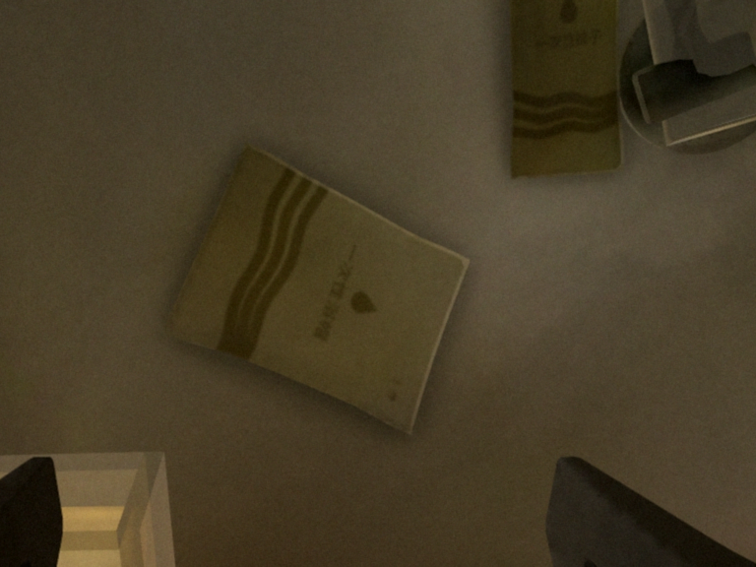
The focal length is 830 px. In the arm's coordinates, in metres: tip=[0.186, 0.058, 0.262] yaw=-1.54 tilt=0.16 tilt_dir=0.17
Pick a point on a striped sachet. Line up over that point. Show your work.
Striped sachet: at (362, 290)
Where the gripper would land: (303, 203)
Gap right in the image ≈ 0.022 m
Gap up in the image ≈ -0.030 m
Image right, in the arm's axes = (cos(yaw), sin(yaw)) = (cos(-1.54), sin(-1.54)) = (0.031, -1.000)
Image up, in the arm's axes = (-sin(yaw), cos(yaw)) = (1.000, 0.031)
Move = gap right × image right + gap up × image up = 0.022 × (0.031, -1.000) + (-0.030) × (1.000, 0.031) = (-0.029, -0.023) m
New position = tip + move = (0.186, 0.058) + (-0.029, -0.023) = (0.157, 0.035) m
Distance to move = √((-0.029)² + (-0.023)²) = 0.037 m
Lined up before moving (within 0.02 m)? 0.037 ≥ 0.02, so no
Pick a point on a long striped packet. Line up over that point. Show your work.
Long striped packet: at (580, 122)
Where the gripper would land: (303, 203)
Gap right in the image ≈ 0.108 m
Gap up in the image ≈ 0.025 m
Image right, in the arm's axes = (cos(yaw), sin(yaw)) = (cos(-1.54), sin(-1.54)) = (0.031, -1.000)
Image up, in the arm's axes = (-sin(yaw), cos(yaw)) = (1.000, 0.031)
Move = gap right × image right + gap up × image up = 0.108 × (0.031, -1.000) + 0.025 × (1.000, 0.031) = (0.028, -0.107) m
New position = tip + move = (0.186, 0.058) + (0.028, -0.107) = (0.214, -0.049) m
Distance to move = √(0.028² + (-0.107)²) = 0.111 m
Lined up before moving (within 0.02 m)? 0.111 ≥ 0.02, so no
